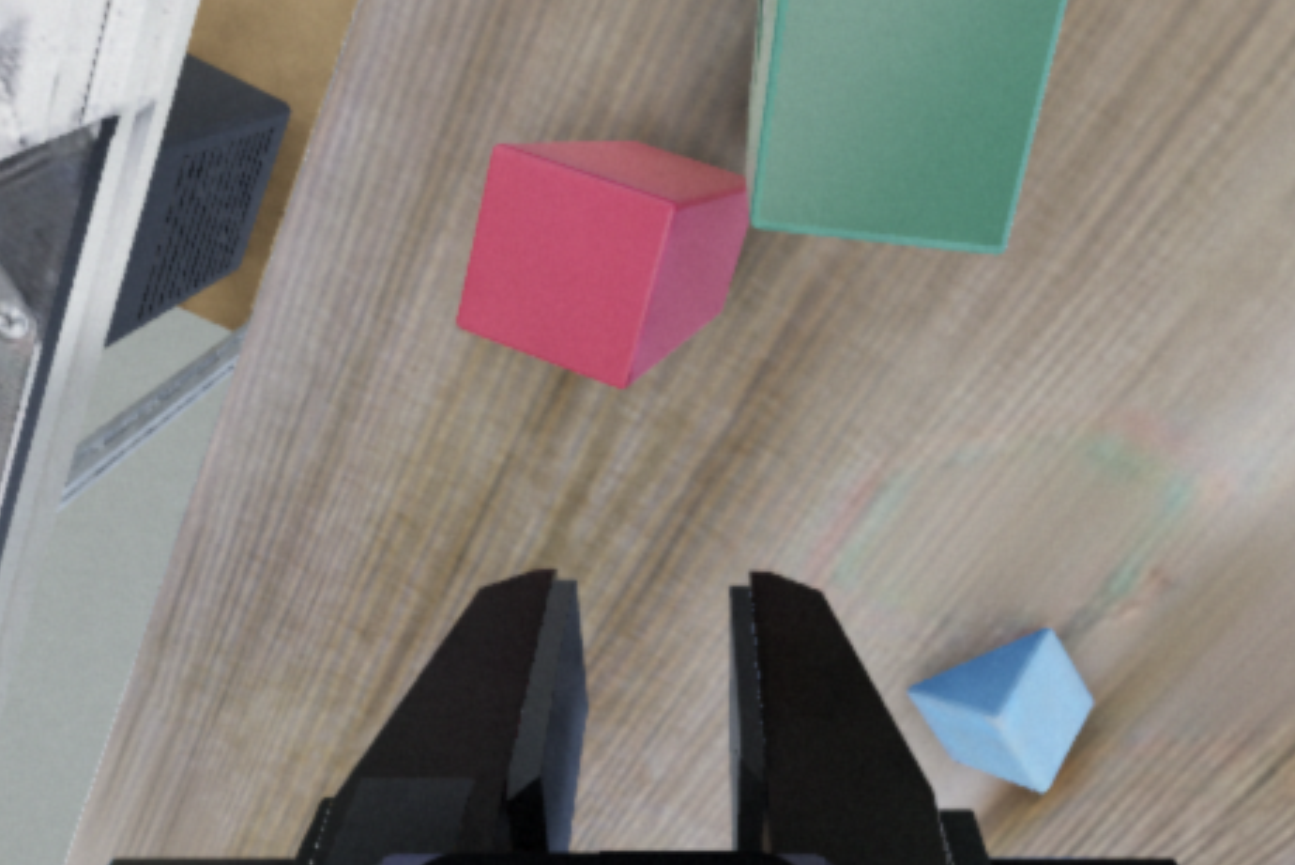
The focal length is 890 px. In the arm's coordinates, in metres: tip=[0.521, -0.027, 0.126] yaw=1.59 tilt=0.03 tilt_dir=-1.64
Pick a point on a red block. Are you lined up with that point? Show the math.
Red block: pixel (617, 243)
Going straight down, the gripper lands at: (684, 368)
Offset right in the picture: about -0.006 m
Offset up in the picture: about 0.048 m
Picture right, in the arm's axes = (cos(yaw), sin(yaw)) = (cos(1.59), sin(1.59)) = (-0.019, 1.000)
Picture up, in the arm's axes = (-sin(yaw), cos(yaw)) = (-1.000, -0.019)
Move = offset right * picture right + offset up * picture up = -0.006 * (-0.019, 1.000) + 0.048 * (-1.000, -0.019) = (-0.048, -0.007) m
Goal = tip + move = (0.521, -0.027) + (-0.048, -0.007) = (0.473, -0.034) m
Distance to move = sqrt((-0.048)^2 + (-0.007)^2) = 0.049 m
Lined up (within 0.02 m)? 0.049 >= 0.02, so no
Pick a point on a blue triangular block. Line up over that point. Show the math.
Blue triangular block: pixel (1028, 725)
Going straight down, the gripper lands at: (684, 368)
Offset right in the picture: about 0.085 m
Offset up in the picture: about -0.089 m
Picture right, in the arm's axes = (cos(yaw), sin(yaw)) = (cos(1.59), sin(1.59)) = (-0.019, 1.000)
Picture up, in the arm's axes = (-sin(yaw), cos(yaw)) = (-1.000, -0.019)
Move = offset right * picture right + offset up * picture up = 0.085 * (-0.019, 1.000) + (-0.089) * (-1.000, -0.019) = (0.087, 0.087) m
Goal = tip + move = (0.521, -0.027) + (0.087, 0.087) = (0.608, 0.060) m
Distance to move = sqrt(0.087^2 + 0.087^2) = 0.123 m
Lined up before moving (within 0.02 m)? 0.123 >= 0.02, so no
